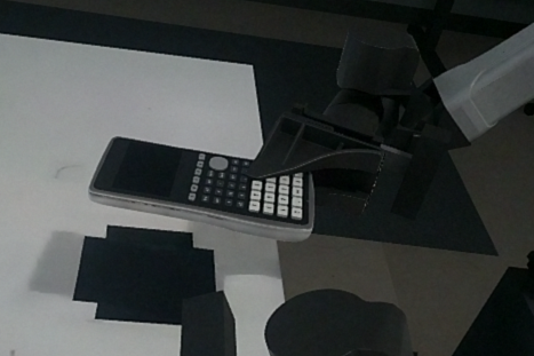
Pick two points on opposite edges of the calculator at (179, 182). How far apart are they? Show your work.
True size ≈ 18.6 cm
Edge pixels: (97, 165), (314, 210)
Size in pixels = √((314 - 97)² + (210 - 165)²) = 222 px
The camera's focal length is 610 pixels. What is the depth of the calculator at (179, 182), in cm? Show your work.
Distance from the camera = focal length × true size / size in pixels = 610 × 18.6 / 222 = 51.1 cm
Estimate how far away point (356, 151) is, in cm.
53.6
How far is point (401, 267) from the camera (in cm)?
190.9
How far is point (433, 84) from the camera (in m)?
0.64
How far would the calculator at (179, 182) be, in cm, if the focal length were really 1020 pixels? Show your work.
Distance from the camera = focal length × true size / size in pixels = 1020 × 18.6 / 222 = 85.5 cm
